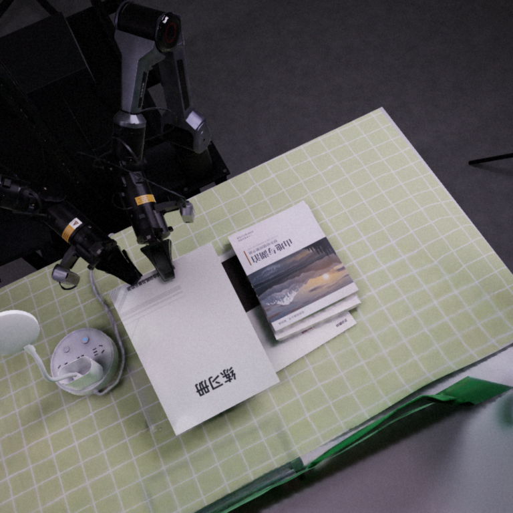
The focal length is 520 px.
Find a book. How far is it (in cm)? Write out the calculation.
Location: (301, 288)
Opposite edges: (251, 285), (331, 245)
Apparent size = √((331 - 251)² + (285 - 245)²) = 89 px
True size ≈ 18.6 cm
Distance = focal length · true size / apparent size = 520 · 18.6 / 89 = 108.7 cm
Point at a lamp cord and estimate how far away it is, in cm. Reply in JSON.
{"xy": [97, 296], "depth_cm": 112.9}
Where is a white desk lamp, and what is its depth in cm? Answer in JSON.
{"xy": [90, 357], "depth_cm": 104.5}
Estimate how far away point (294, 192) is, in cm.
118.8
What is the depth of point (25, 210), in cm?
93.1
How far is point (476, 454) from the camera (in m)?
0.911
